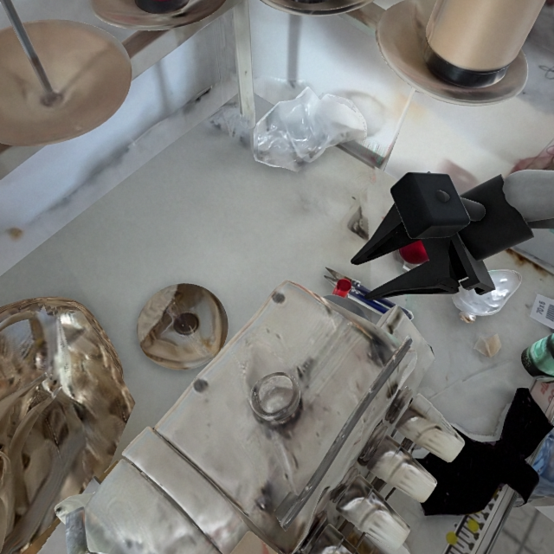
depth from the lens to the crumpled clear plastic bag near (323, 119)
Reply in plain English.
Estimated at 23.4 inches.
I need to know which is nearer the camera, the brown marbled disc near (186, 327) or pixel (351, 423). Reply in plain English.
It looks like pixel (351, 423) is nearer.
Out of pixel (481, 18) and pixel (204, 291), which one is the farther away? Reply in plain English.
Probably pixel (204, 291).
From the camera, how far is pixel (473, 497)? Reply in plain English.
16.6 inches.
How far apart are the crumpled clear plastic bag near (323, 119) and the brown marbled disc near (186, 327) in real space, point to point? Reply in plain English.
Close to 12.5 inches.
